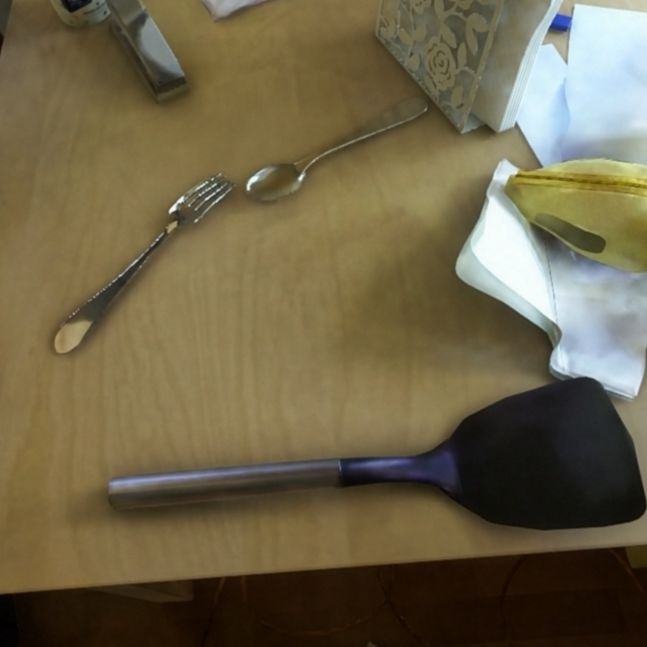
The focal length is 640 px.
From where the picture was taken, the spot at pixel (493, 534) is about 45 centimetres away.
The camera sees the silver utensil seen at (78, 326) at a depth of 50 centimetres.
From the lens, the spatula seen at (560, 455) is about 44 centimetres away.
In the comparison between the spot at pixel (9, 111) and the spot at pixel (629, 403), the closer to the camera is the spot at pixel (629, 403).
The spot at pixel (427, 564) sits deeper in the scene than the spot at pixel (56, 355), by 64 centimetres.
The distance between the lens and the spot at pixel (553, 411) is 45 centimetres.
From where the picture was taken, the spot at pixel (419, 359) is about 50 centimetres away.
The distance from the spot at pixel (553, 411) to the spot at pixel (9, 111) is 57 centimetres.
